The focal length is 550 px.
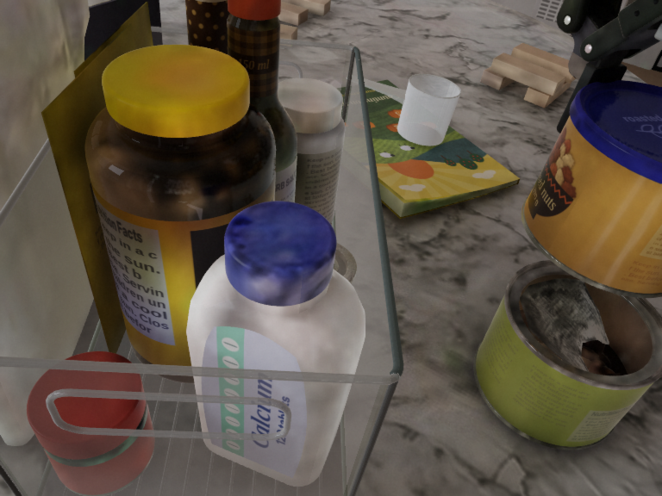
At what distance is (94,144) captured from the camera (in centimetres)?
21.6

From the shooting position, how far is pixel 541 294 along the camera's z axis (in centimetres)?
30.0

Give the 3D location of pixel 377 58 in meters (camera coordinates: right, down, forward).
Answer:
(0.054, -0.222, 0.643)

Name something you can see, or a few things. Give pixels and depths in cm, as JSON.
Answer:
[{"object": "wooden block", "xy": [521, 68], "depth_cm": 59.0}]

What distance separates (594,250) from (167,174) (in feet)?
0.611

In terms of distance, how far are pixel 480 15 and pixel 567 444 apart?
66.9 cm

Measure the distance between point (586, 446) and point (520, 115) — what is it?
376mm

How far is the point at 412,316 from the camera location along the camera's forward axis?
35.5cm

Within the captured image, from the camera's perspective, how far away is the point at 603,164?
0.755ft

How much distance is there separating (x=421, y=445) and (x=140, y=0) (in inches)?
14.17

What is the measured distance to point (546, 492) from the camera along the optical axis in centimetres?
27.8

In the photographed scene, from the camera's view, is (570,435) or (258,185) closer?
(258,185)

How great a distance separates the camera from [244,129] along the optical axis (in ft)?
0.744

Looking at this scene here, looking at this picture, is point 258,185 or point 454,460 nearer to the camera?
point 258,185

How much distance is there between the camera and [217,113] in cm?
20.4

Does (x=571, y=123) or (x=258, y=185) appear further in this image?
(x=571, y=123)

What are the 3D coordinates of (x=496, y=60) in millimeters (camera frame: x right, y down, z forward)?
(181, -205, 602)

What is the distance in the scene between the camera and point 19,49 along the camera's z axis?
8.67 inches
